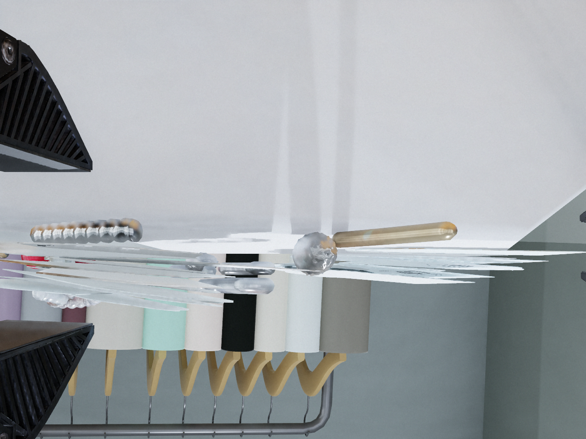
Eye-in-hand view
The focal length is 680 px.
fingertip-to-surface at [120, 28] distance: 8.9 cm
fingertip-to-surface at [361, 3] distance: 15.3 cm
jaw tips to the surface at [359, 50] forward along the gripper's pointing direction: 7.8 cm
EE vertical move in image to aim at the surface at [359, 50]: up
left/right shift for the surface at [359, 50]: 8.8 cm right
